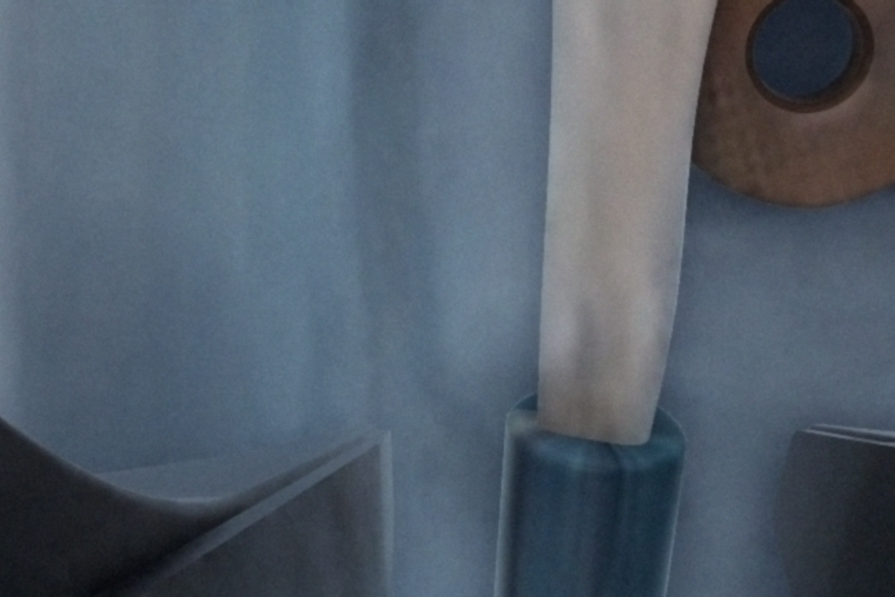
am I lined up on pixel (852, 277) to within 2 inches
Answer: yep
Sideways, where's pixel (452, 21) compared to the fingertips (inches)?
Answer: left 0.5 inches
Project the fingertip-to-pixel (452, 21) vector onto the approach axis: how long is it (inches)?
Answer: 1.0 inches
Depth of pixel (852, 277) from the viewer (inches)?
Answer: 4.4 inches
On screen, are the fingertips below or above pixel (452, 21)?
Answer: below
